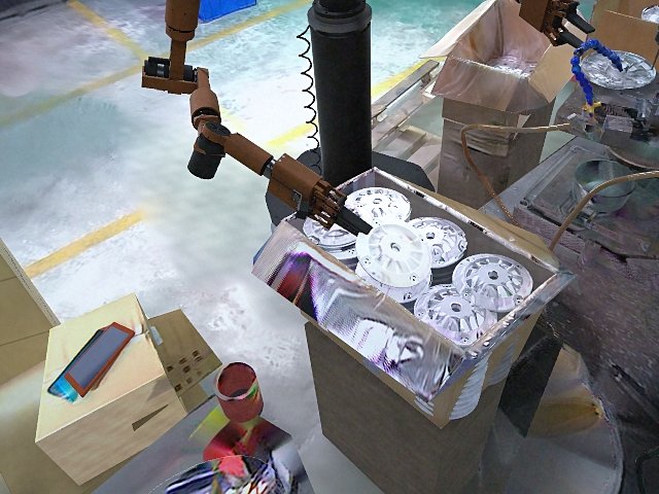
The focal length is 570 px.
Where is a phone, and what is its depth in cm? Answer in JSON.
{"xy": [87, 373], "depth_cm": 117.5}
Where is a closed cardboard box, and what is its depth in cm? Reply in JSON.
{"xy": [78, 451], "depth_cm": 117.6}
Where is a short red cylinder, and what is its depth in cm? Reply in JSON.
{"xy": [243, 409], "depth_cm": 102.2}
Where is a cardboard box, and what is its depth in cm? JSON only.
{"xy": [353, 422], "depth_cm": 147.1}
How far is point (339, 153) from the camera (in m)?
1.691
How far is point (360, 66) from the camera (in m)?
1.499
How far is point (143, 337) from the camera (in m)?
1.239
